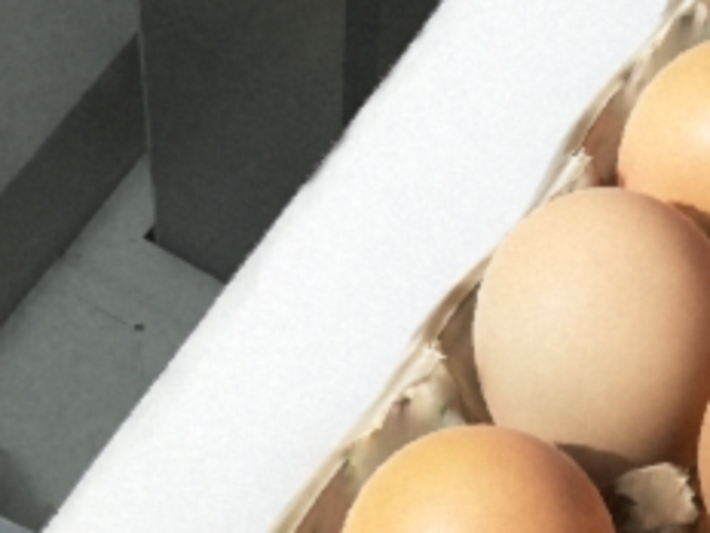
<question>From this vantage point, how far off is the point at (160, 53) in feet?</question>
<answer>Approximately 3.9ft</answer>
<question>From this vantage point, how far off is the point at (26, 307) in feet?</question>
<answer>Approximately 4.3ft</answer>
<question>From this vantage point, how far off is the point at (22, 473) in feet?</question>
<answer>Approximately 4.2ft</answer>
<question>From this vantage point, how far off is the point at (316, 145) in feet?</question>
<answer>Approximately 3.8ft</answer>
